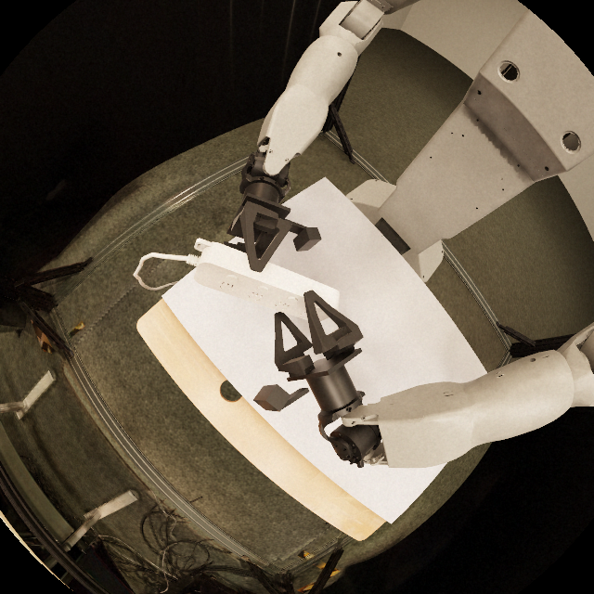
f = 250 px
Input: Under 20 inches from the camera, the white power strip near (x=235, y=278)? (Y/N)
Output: Y
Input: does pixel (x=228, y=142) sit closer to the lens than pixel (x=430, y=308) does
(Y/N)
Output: N
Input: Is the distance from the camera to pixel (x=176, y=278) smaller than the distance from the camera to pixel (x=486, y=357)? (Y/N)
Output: Y
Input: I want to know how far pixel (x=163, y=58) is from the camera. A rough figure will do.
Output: Roughly 27 inches
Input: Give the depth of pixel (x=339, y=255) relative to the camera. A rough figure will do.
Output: Roughly 23 inches
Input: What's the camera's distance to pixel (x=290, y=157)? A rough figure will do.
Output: Roughly 15 inches
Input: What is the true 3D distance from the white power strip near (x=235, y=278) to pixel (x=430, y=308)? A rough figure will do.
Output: Roughly 20 inches
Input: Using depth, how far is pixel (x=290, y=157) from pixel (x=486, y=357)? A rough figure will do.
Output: Roughly 68 inches
